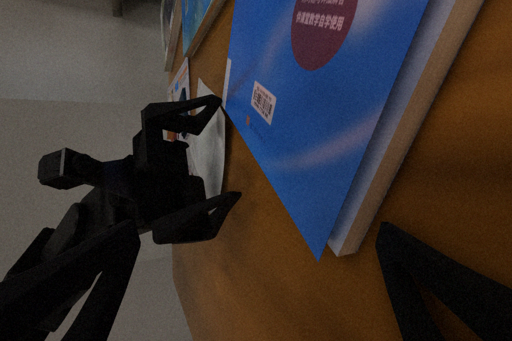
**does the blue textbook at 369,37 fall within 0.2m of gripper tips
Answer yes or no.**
yes

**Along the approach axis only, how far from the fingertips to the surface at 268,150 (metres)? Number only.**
0.069

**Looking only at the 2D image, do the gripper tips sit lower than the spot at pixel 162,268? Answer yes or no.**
no

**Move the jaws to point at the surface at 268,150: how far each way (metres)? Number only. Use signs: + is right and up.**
+0.004, +0.003

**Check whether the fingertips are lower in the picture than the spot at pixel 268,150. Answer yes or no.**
yes

